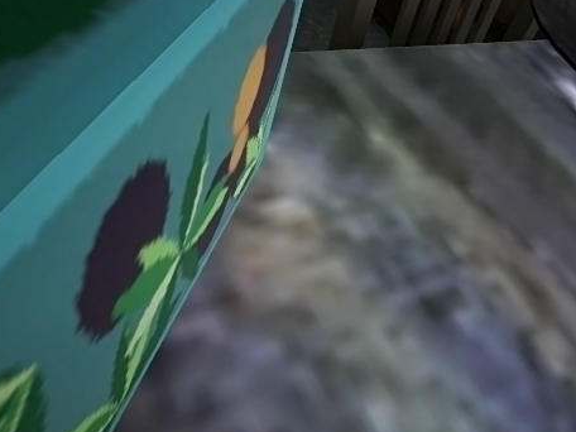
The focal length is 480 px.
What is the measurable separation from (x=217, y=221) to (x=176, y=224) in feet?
0.162

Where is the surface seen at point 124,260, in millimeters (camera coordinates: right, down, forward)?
(-26, 7, 77)

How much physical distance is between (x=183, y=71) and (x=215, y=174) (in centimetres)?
5.0

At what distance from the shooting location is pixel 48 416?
7.2 centimetres

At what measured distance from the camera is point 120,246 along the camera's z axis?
7.3 cm

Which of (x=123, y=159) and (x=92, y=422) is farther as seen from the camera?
(x=92, y=422)

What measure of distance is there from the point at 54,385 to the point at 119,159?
0.035m

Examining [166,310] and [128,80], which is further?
[166,310]

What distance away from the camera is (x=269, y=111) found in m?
0.162

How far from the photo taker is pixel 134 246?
0.079 metres

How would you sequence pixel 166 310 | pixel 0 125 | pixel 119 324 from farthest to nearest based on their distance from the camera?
pixel 166 310
pixel 119 324
pixel 0 125

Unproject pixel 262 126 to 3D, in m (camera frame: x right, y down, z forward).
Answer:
(-0.009, -0.029, 0.159)

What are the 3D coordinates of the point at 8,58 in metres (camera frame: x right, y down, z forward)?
(-0.029, -0.016, 0.051)

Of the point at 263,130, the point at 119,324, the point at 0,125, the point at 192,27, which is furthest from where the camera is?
the point at 263,130

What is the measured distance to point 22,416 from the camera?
63 millimetres

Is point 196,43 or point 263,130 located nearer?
point 196,43

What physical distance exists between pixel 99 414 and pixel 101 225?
0.058 meters

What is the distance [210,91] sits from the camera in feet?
0.281

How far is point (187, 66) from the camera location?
70 millimetres

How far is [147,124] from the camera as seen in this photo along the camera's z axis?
6.4 centimetres

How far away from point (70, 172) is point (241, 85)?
64 millimetres

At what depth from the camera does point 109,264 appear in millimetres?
71

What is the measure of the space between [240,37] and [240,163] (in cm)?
5.9
